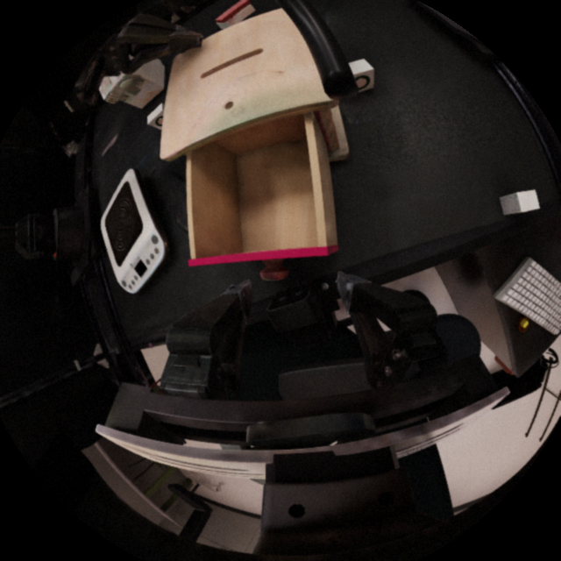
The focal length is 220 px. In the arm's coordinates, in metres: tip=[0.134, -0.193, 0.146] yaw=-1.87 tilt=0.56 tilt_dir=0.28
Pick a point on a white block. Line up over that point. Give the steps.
White block: at (508, 203)
Spot straight below the gripper: (315, 267)
Error right in the image ≈ 0.230 m
Error up in the image ≈ 0.067 m
Image right, in the arm's axes = (cos(yaw), sin(yaw)) = (cos(-1.87), sin(-1.87)) = (-0.295, -0.956)
Image up, in the arm's axes = (-sin(yaw), cos(yaw)) = (0.956, -0.295)
Move = error right × image right + error up × image up = 0.230 × (-0.295, -0.956) + 0.067 × (0.956, -0.295) = (-0.004, -0.240) m
Goal = tip + move = (0.134, -0.193) + (-0.004, -0.240) = (0.130, -0.433) m
Distance to move = √((-0.004)² + (-0.240)²) = 0.240 m
Lined up already (within 0.02 m)? 0.240 ≥ 0.02, so no
